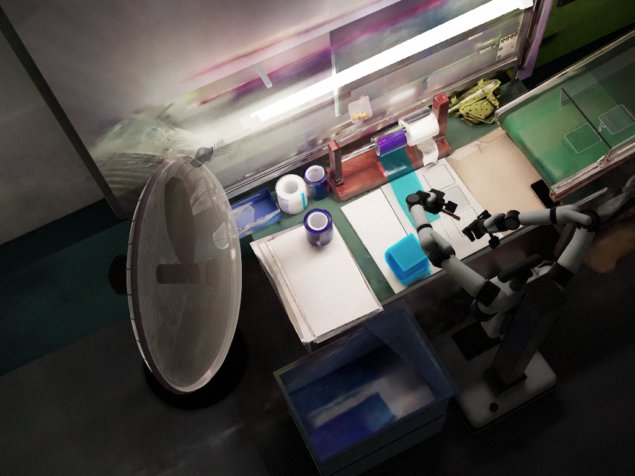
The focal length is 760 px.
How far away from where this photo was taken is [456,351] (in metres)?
3.706

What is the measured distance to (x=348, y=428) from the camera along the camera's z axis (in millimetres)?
3427

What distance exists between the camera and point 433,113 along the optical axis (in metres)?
3.381

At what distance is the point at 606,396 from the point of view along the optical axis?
147.80 inches

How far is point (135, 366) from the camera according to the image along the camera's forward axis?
13.068 ft

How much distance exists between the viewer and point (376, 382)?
3.514 meters

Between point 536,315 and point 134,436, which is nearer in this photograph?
point 536,315

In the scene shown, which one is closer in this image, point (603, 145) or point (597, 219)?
point (597, 219)

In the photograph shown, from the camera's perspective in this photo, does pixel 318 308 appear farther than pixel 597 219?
Yes

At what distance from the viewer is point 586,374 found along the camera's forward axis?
3.809 m

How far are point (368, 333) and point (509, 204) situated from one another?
2.815 feet

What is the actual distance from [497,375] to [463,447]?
0.438m

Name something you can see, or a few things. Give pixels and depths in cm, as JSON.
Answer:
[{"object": "large fan", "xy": [202, 254], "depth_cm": 279.0}, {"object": "blue open container", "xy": [251, 214], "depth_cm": 339.0}, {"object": "dark blue crate", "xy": [363, 410], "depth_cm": 346.0}, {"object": "clear conveyor cover", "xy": [603, 100], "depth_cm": 318.2}, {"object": "reddish-brown film dispenser", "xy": [407, 154], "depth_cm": 352.9}]

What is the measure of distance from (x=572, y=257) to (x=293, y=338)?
5.419 feet

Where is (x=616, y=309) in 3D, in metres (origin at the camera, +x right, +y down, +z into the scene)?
(1.549, 0.371, 3.953)

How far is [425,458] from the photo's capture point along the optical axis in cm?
367.7

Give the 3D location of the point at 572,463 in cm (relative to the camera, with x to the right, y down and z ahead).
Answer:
(120.8, 107.0, 362.2)

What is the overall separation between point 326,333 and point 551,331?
137.8 centimetres
